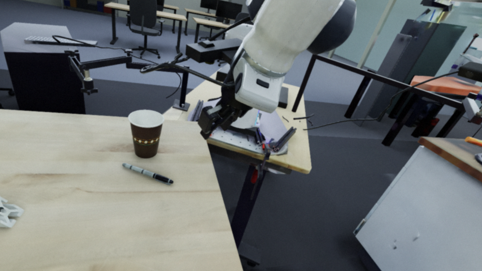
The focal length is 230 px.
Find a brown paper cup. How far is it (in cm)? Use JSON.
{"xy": [142, 127], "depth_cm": 55.2}
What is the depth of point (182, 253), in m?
0.41
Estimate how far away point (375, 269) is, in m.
1.35
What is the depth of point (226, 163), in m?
2.09
